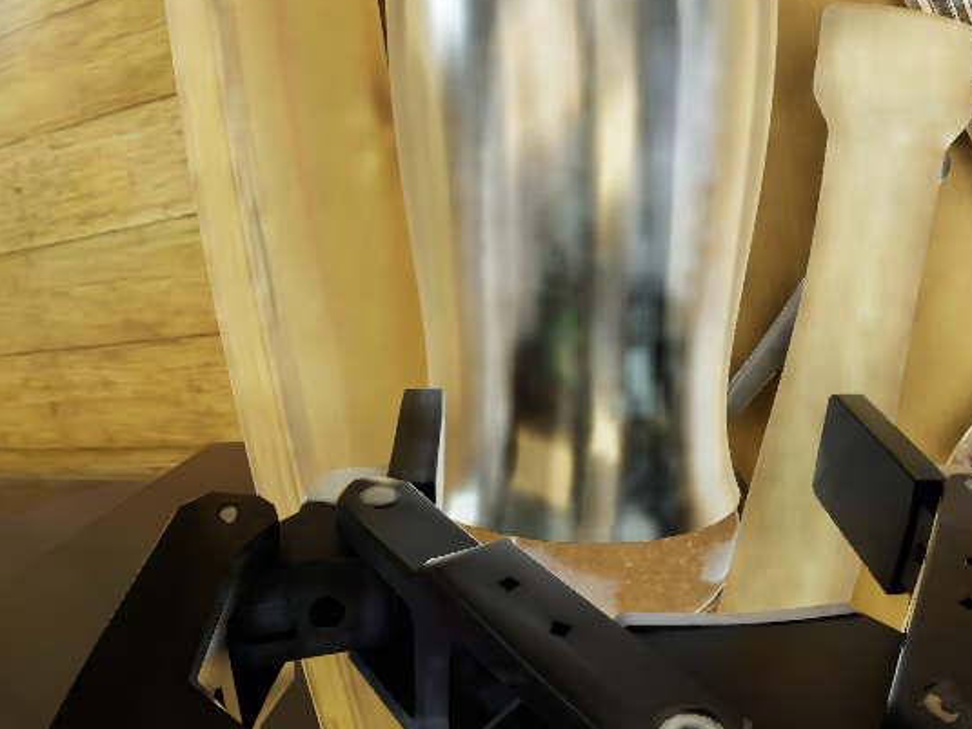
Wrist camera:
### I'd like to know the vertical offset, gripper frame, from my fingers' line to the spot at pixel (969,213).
Up by 3.2 cm

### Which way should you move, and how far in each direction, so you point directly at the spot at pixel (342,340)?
Left by 6.1 cm, up by 0.4 cm

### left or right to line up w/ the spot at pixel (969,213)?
Right

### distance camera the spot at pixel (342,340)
20.4 cm

